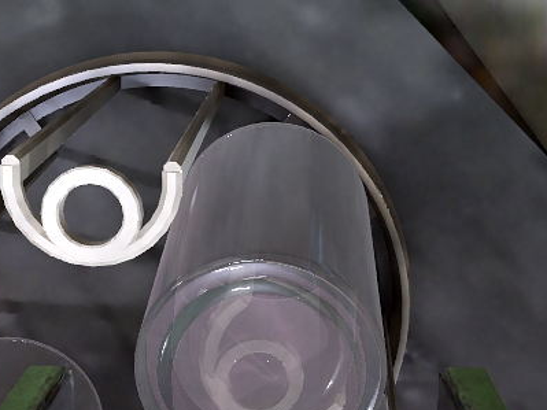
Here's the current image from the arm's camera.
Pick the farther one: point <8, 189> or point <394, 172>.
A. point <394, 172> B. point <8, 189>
A. point <394, 172>
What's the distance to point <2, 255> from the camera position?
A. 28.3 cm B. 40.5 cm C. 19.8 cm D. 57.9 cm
A. 28.3 cm
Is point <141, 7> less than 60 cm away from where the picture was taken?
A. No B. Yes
B. Yes
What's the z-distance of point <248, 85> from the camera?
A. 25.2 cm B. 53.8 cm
A. 25.2 cm
